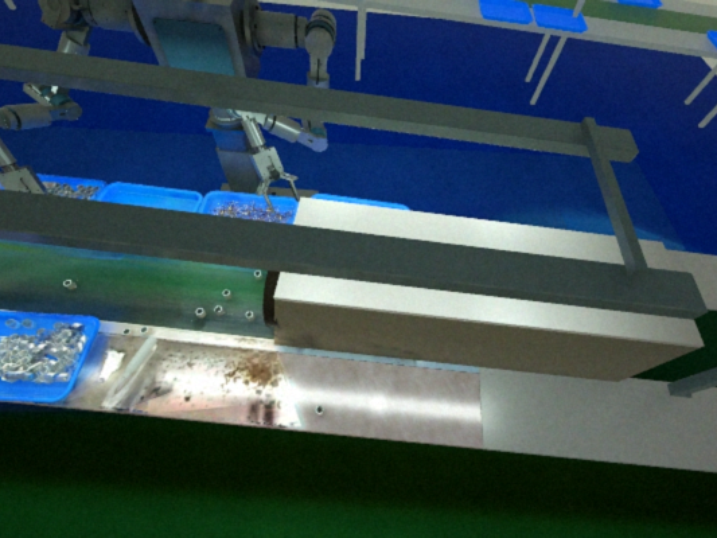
The blue tray at <213, 198> sits 1.6 m from the camera.
The spot at pixel <246, 188> and the spot at pixel <22, 394> differ in depth, and the closer of them is the spot at pixel <22, 394>.
Relative to the camera, the spot at pixel <272, 319> sits at a depth of 1.1 m.
In this image, the depth of the spot at pixel <89, 276> is roughly 1.4 m.
The camera sees the spot at pixel <199, 28> at a depth of 1.1 m.
Relative to the camera, the spot at pixel <50, 109> sits at a depth of 1.3 m.
In this image, the depth of the spot at pixel <307, 288> is roughly 1.0 m.
